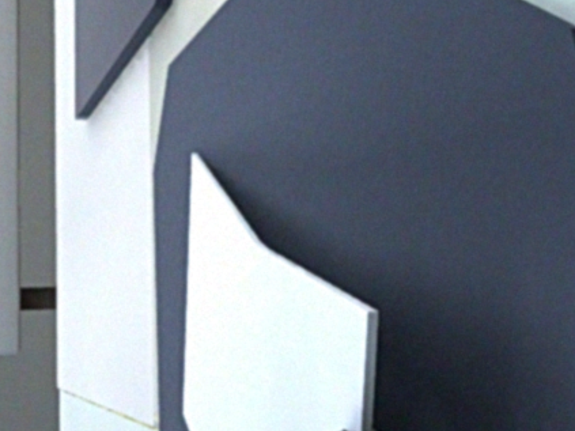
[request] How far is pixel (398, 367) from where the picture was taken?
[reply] about 30.9 centimeters
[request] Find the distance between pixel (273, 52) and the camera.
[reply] about 41.9 centimeters
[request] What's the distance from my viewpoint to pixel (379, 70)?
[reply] about 32.3 centimeters
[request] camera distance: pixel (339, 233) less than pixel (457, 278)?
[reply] no
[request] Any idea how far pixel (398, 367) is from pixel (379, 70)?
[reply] about 8.4 centimeters
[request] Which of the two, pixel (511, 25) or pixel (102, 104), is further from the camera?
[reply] pixel (102, 104)
